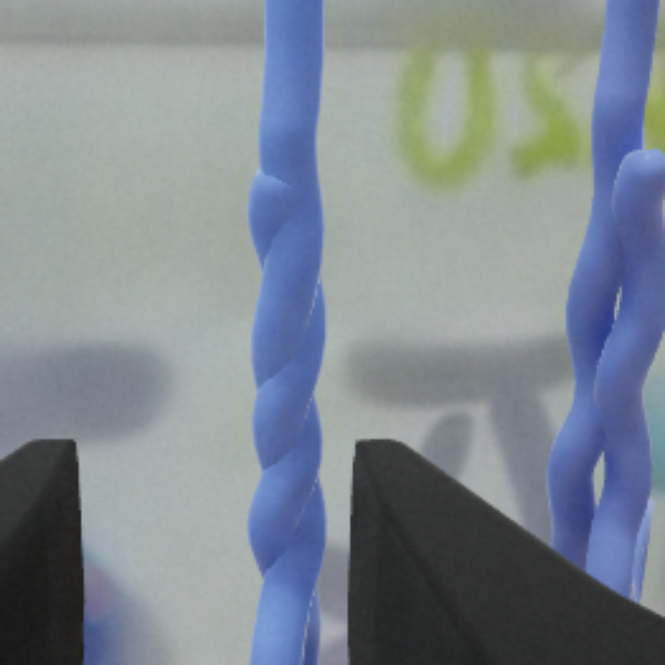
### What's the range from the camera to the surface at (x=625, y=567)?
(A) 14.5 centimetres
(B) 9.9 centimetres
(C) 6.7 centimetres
A

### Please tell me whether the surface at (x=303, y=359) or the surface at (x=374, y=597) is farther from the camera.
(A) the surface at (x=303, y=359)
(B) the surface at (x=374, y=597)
A

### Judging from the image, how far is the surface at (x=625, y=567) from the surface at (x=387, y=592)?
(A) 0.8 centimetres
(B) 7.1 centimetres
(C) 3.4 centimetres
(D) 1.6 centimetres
B

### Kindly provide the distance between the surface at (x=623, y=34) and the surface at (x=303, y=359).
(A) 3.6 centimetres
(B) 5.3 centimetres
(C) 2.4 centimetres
A

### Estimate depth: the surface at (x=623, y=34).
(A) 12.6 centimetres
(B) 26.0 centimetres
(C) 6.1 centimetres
A

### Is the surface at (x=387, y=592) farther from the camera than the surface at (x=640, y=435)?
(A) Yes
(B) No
B

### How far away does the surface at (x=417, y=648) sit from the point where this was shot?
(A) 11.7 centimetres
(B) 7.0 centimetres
B

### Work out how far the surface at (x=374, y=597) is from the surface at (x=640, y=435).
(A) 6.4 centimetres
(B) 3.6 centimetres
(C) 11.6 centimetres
A

